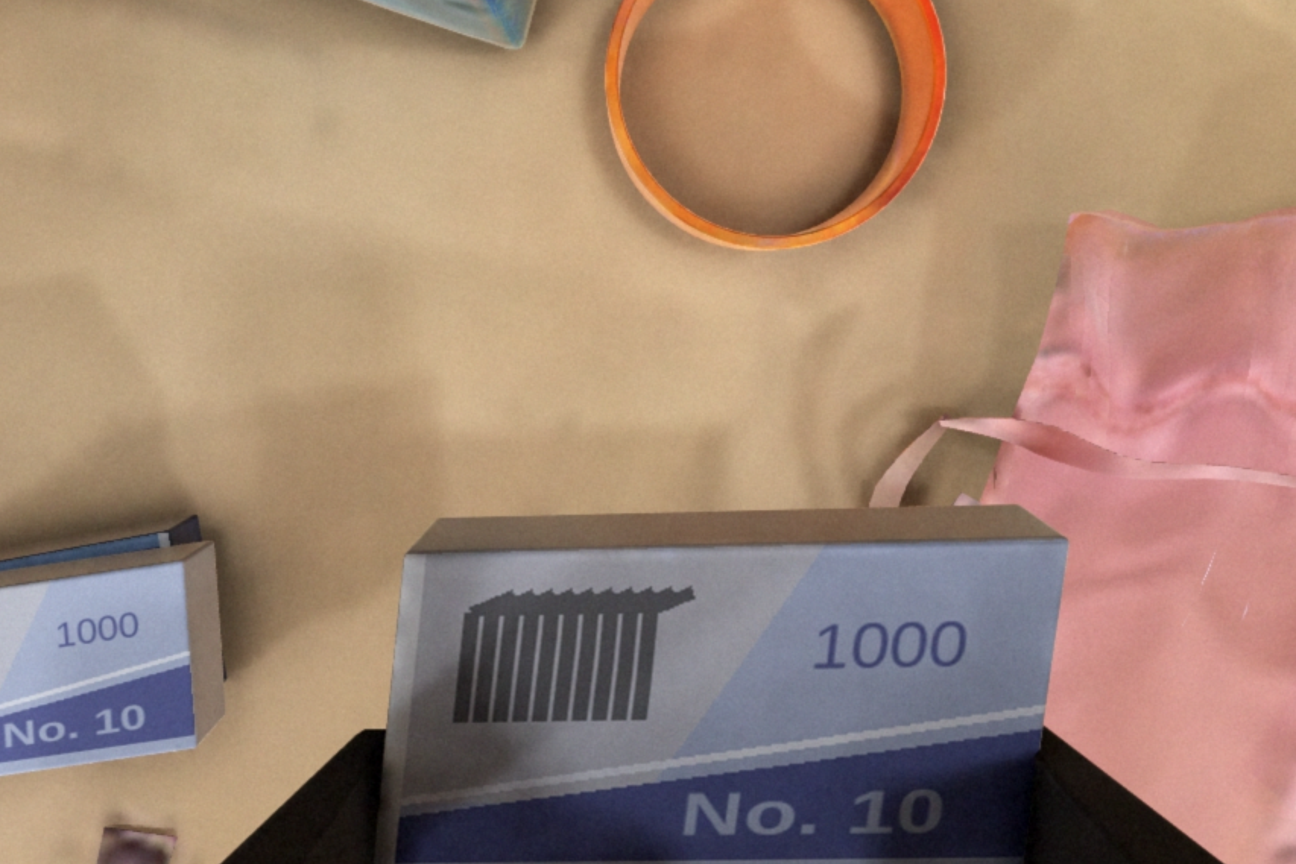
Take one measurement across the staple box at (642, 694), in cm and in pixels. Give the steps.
Physical span ~ 6.0 cm
Opposite edges: (389, 697), (1048, 691)
Apparent span = sqrt((1048 - 389)**2 + (697 - 691)**2) = 659 px
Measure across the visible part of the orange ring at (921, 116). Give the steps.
Physical span ~ 5.6 cm
Opposite edges: (604, 75), (946, 75)
Apparent span = 946 - 604 = 342 px
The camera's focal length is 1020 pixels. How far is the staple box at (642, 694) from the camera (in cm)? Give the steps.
Depth = focal length * physical span / apparent span = 1020 * 6.0 / 659 = 9.3 cm
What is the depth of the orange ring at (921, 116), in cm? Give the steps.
Depth = focal length * physical span / apparent span = 1020 * 5.6 / 342 = 16.7 cm
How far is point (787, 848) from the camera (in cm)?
9.4
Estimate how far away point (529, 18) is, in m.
0.18
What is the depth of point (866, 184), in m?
0.19
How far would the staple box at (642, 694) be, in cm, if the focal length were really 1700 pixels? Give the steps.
Depth = focal length * physical span / apparent span = 1700 * 6.0 / 659 = 15.5 cm
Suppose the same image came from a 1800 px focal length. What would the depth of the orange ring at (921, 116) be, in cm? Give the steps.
Depth = focal length * physical span / apparent span = 1800 * 5.6 / 342 = 29.5 cm
